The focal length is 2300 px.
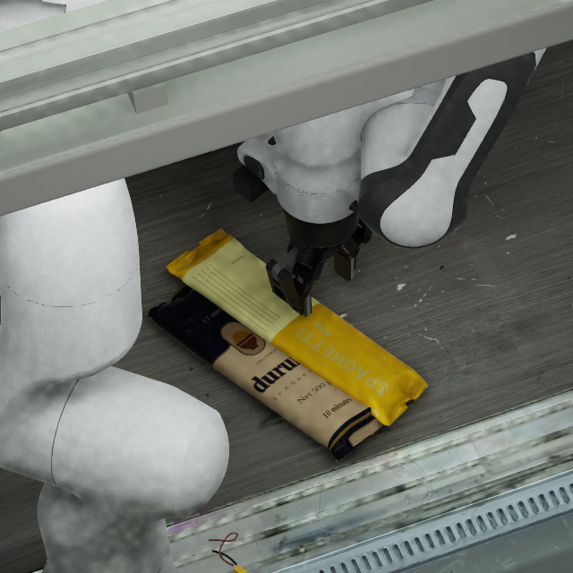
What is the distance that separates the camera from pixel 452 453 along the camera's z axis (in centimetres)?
231.7

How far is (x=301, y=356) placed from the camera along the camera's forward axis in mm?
2365

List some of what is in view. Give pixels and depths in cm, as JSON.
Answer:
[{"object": "black beige pasta bag", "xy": [336, 421], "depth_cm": 231.0}, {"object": "yellow pasta bag", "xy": [260, 311], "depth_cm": 240.2}]

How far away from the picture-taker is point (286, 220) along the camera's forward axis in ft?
7.452

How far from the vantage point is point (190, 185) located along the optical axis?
8.398 feet

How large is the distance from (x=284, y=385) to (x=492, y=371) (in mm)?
219

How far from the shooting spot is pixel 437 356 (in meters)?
2.396

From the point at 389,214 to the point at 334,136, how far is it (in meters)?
0.098

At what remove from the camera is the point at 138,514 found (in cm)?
189.9

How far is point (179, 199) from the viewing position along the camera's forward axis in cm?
254.8

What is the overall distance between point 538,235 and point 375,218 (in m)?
0.437

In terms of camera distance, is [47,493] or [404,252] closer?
[47,493]

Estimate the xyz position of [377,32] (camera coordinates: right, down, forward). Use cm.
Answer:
(5.5, -15.3, 138.8)

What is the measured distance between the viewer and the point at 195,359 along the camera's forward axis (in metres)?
2.412

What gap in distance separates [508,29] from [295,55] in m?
0.130

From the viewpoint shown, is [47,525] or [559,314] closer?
[47,525]

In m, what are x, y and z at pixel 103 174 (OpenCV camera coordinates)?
(-0.108, -0.066, 1.362)

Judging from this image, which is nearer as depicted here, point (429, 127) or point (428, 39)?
point (428, 39)
